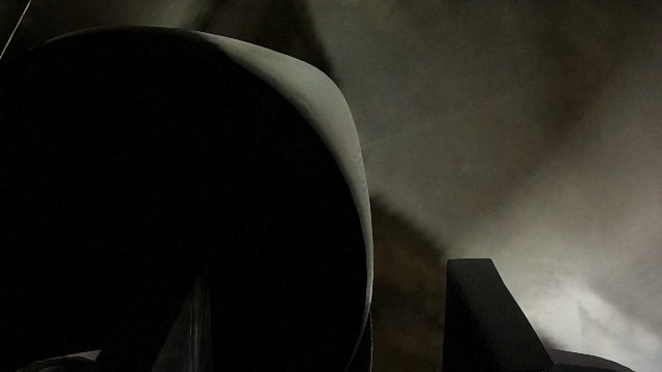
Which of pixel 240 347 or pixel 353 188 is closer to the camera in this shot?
pixel 353 188

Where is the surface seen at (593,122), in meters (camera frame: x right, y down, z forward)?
(0.097, -0.024, 0.284)

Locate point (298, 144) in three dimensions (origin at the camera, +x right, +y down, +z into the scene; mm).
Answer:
(-12, -16, 287)

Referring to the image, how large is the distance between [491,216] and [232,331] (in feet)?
0.432

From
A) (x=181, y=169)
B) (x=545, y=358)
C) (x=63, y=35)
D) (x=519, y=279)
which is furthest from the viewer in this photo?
(x=519, y=279)

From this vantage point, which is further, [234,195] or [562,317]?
[562,317]

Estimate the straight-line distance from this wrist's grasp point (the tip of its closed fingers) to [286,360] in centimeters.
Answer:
5.5

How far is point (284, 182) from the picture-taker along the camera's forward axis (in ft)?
0.955

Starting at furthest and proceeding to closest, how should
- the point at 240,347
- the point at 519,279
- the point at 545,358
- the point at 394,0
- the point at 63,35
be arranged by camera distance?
the point at 519,279, the point at 394,0, the point at 240,347, the point at 63,35, the point at 545,358

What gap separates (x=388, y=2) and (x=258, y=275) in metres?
0.115

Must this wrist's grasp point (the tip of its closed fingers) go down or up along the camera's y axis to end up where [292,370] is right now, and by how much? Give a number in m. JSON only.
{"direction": "down", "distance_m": 0.019}

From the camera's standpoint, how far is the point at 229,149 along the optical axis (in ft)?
0.953

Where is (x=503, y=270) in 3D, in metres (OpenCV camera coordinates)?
(0.068, 0.033, 0.301)

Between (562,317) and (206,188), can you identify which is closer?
(206,188)

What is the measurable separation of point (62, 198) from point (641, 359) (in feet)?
0.756

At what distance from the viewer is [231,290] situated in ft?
0.736

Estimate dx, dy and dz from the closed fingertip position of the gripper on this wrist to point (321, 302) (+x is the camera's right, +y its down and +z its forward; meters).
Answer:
(-0.002, 0.007, 0.063)

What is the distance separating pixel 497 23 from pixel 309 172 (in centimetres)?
8.8

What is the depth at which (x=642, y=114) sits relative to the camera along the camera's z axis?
0.281 m

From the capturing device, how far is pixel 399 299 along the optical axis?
0.308m

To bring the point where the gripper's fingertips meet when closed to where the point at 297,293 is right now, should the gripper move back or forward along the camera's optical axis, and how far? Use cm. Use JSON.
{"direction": "forward", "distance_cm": 8.5}

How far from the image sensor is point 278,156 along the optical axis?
0.289 meters

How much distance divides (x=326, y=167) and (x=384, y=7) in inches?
6.38

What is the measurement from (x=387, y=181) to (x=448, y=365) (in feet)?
0.599

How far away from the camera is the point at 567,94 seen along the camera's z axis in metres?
0.282

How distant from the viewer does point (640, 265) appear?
0.294 metres

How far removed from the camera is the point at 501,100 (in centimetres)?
28.5
